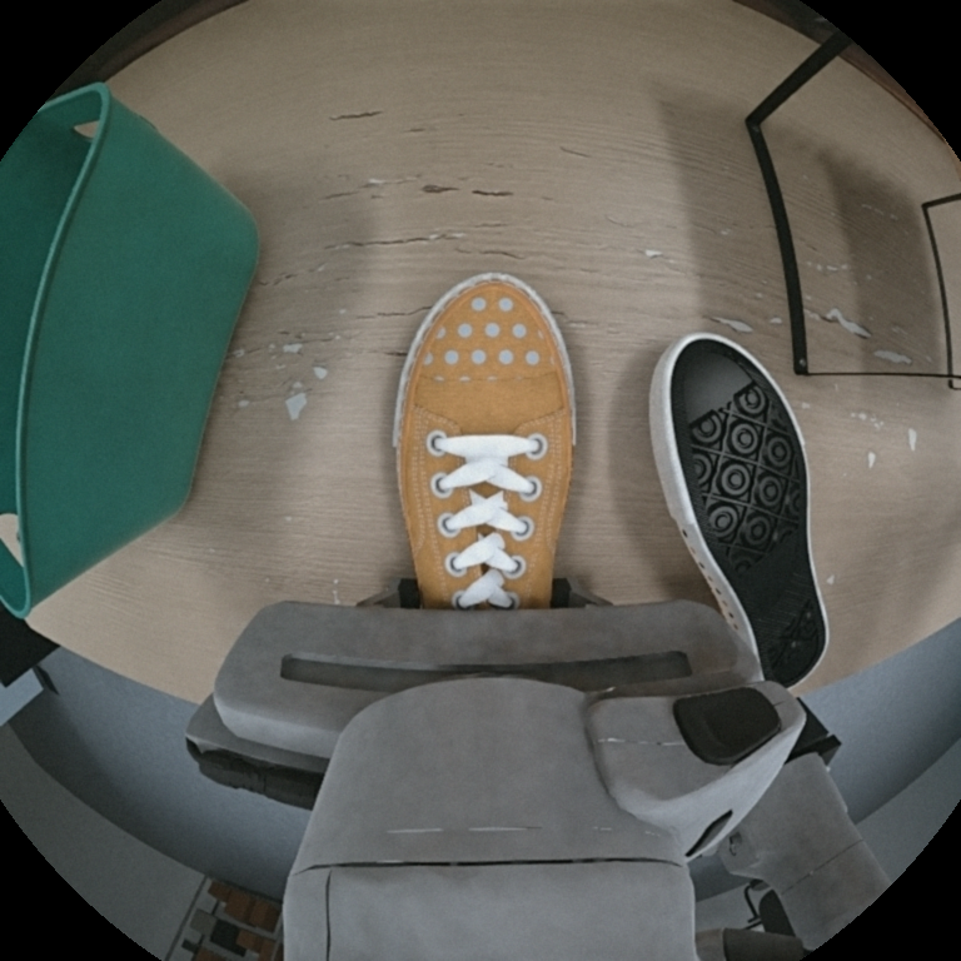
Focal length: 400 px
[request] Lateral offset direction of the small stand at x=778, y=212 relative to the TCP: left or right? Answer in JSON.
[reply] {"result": "right"}
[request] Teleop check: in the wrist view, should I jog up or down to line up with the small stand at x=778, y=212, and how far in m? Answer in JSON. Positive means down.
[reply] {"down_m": -0.246}
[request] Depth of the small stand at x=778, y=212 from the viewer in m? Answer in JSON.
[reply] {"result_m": 0.173}
